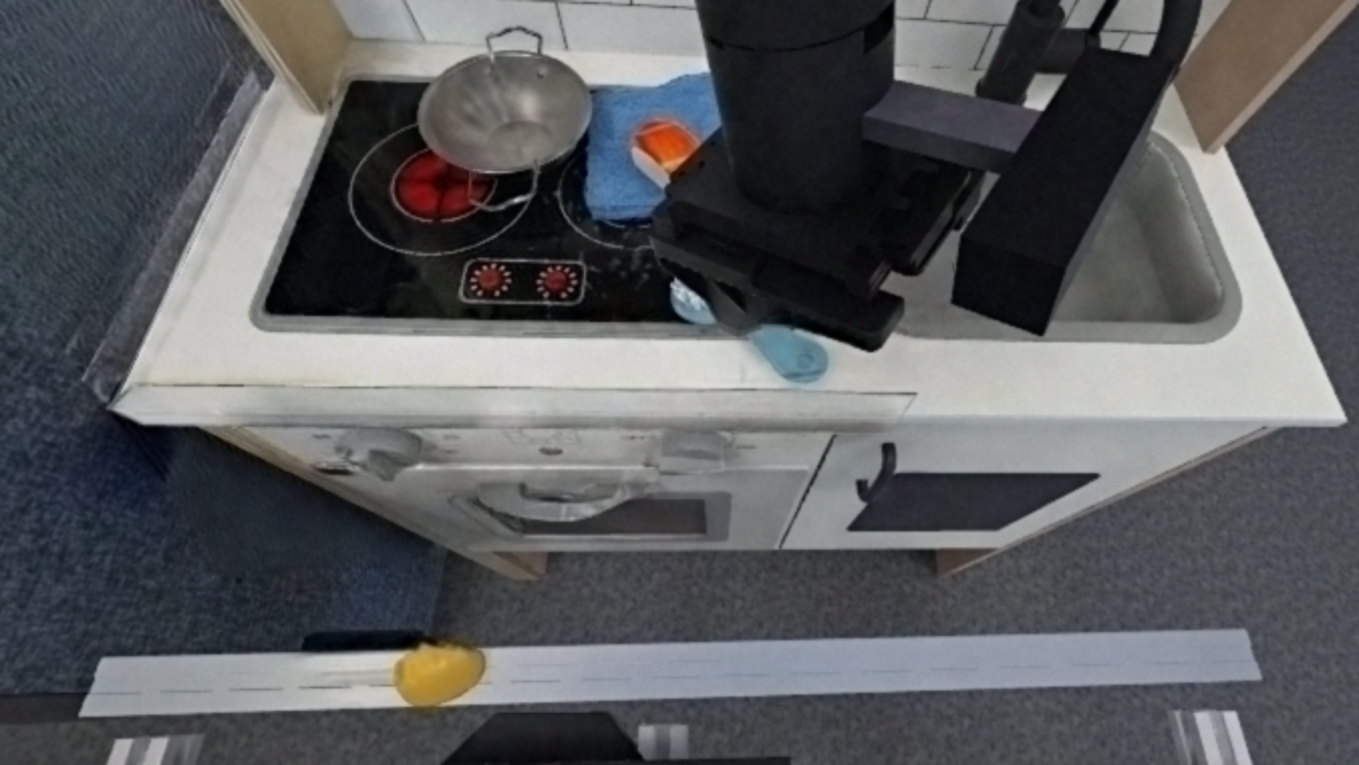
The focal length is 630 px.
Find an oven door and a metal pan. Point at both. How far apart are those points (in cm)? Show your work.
Oven door: pixel (731, 496), depth ≈ 50.2 cm
Metal pan: pixel (510, 111), depth ≈ 40.7 cm
Offset across the image ≈ 30.0 cm
Depth offset = 50.2 - 40.7 = 9.5 cm
Total distance = √(offset across the image² + depth offset²) = √(30.0² + 9.5²) = 31.5 cm
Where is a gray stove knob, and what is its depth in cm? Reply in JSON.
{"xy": [373, 449], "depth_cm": 35.6}
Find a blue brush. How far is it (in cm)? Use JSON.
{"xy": [780, 345], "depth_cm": 34.8}
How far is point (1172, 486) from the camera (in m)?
1.066
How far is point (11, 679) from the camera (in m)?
0.392
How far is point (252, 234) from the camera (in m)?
0.363
